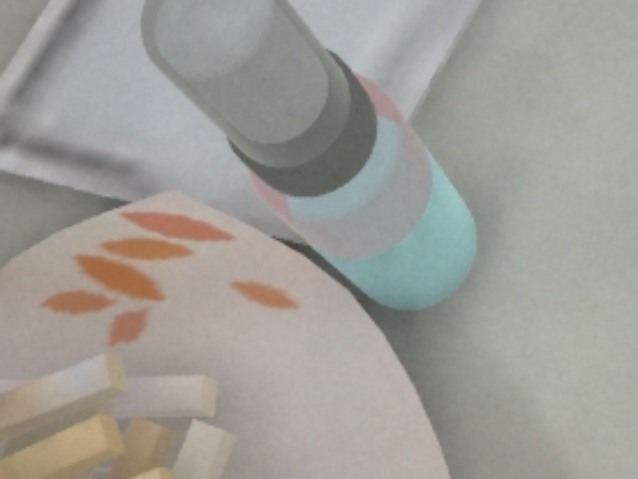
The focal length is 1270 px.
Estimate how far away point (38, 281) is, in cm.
29.0
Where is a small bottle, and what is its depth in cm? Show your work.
Position in the image: (354, 220)
Opposite edges: (308, 242), (422, 142)
Apparent span = √((422 − 308)² + (242 − 142)²) = 152 px
Real span ≈ 2.7 cm
Depth = focal length × real span ÷ apparent span = 1270 × 2.7 ÷ 152 = 22.6 cm
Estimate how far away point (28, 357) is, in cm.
28.2
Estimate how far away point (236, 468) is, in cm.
26.1
